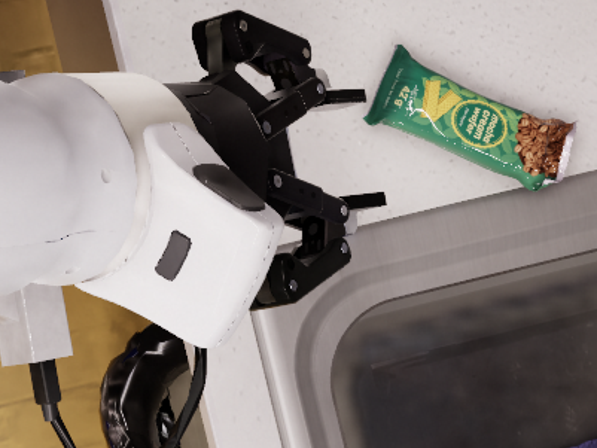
**Is pixel 81,70 nearer the camera than the green snack bar located at 539,157, or is it the reverse? Tell me briefly.**
the green snack bar located at 539,157

**Camera-to-pixel 503,218 range? Report lengths in feet. Tell me briefly.**
Close to 4.2 feet.

**Not the pixel distance, the real one: how far is the green snack bar located at 539,157 from pixel 536,392? Report lengths in feet. Answer in a sentence.**
That's roughly 0.7 feet.

**What's the distance to pixel 529,264 from the camera position? Report lengths in feet. Tell me briefly.**
About 4.2 feet from the camera.

**Pixel 143,67 — depth? Report lengths in feet. Tell me briefly.**
4.1 feet from the camera.

**From this vantage point, how far off is pixel 536,392? Report lengths in feet. Tell me briefly.**
Roughly 4.6 feet.

**Checking: how far is pixel 81,70 from pixel 596,386? Report lengths in feet. Answer in a sentence.**
I'd say 2.1 feet.

**How far off is pixel 143,67 from pixel 529,264? Report lengths in feet. Tell me briefly.**
Looks like 0.9 feet.

